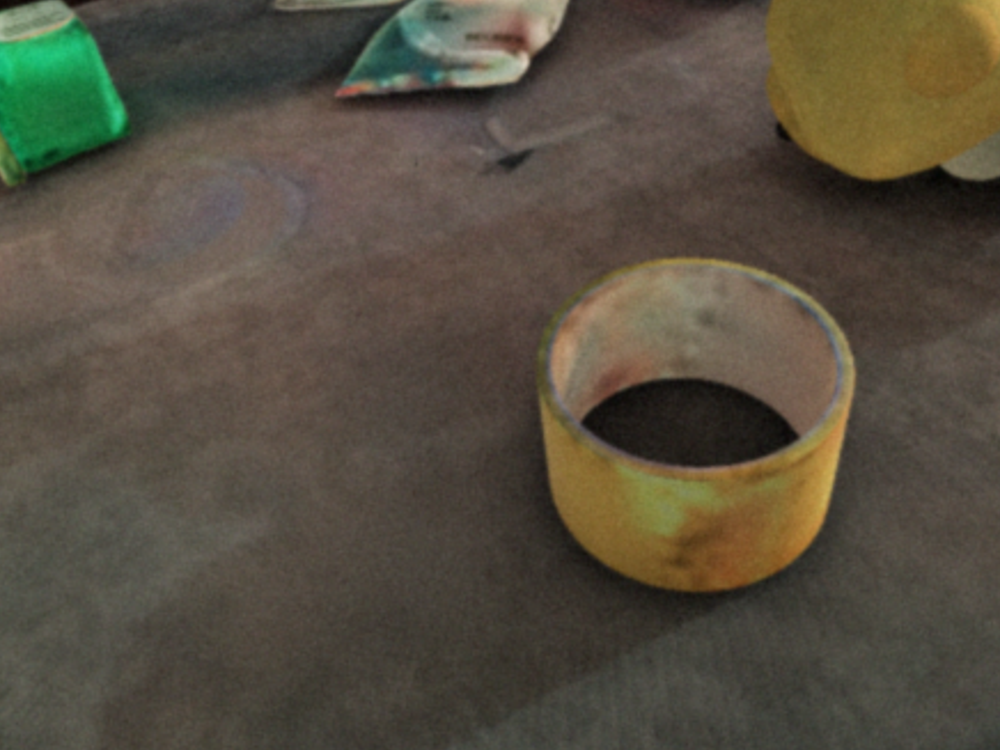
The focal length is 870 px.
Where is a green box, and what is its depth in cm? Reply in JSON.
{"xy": [74, 113], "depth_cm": 44.9}
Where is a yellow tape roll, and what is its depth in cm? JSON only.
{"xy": [576, 372], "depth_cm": 27.7}
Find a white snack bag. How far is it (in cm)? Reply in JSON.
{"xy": [457, 26], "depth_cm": 48.7}
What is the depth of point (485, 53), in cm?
48.1
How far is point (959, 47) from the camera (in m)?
0.280
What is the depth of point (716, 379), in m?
0.298
